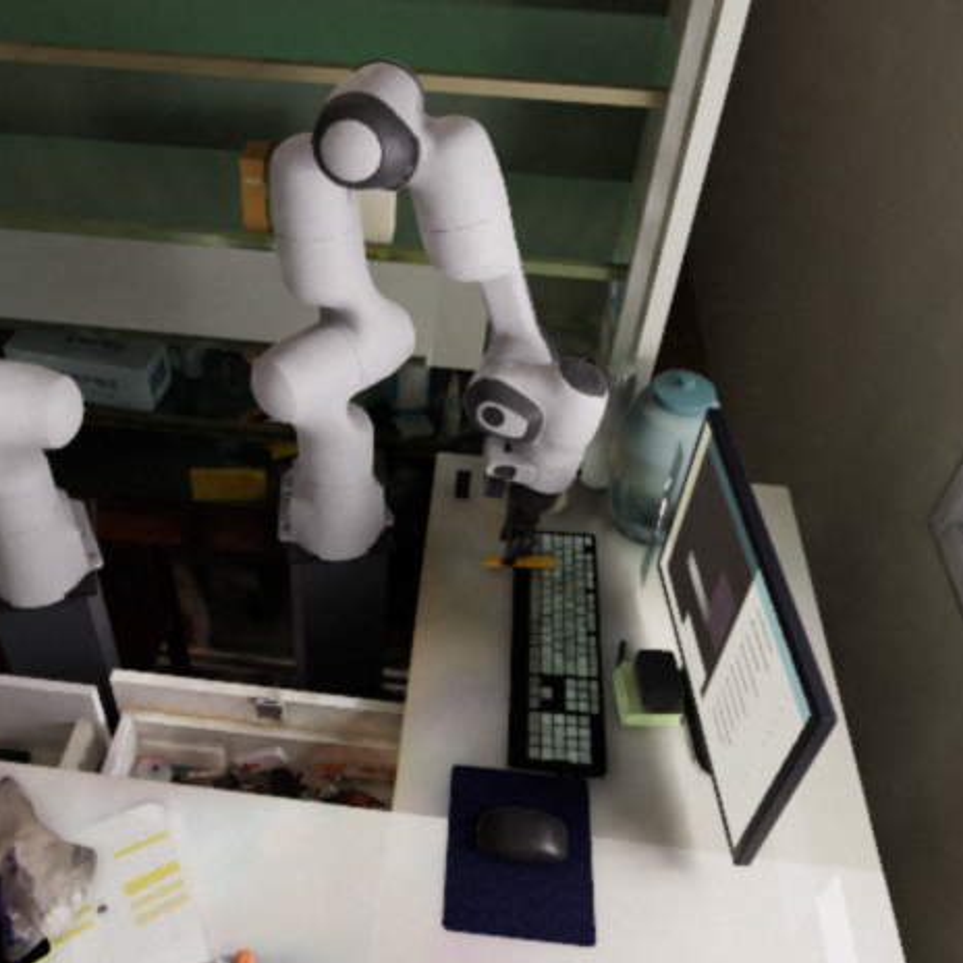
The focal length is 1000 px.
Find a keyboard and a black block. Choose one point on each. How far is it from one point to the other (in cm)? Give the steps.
Keyboard: at (565, 704), depth: about 135.6 cm
Black block: at (652, 702), depth: about 131.5 cm
Offset in the image plane: about 10.8 cm
Depth offset = 135.6 - 131.5 = 4.1 cm
Total distance = sqrt(offset in the image plane^2 + depth offset^2) = sqrt(10.8^2 + 4.1^2) = 11.6 cm
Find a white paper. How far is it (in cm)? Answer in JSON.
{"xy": [146, 858], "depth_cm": 119.9}
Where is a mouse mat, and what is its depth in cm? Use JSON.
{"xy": [513, 912], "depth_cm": 116.2}
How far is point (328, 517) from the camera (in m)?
1.505
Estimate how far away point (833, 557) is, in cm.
199.0
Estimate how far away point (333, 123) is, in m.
1.071
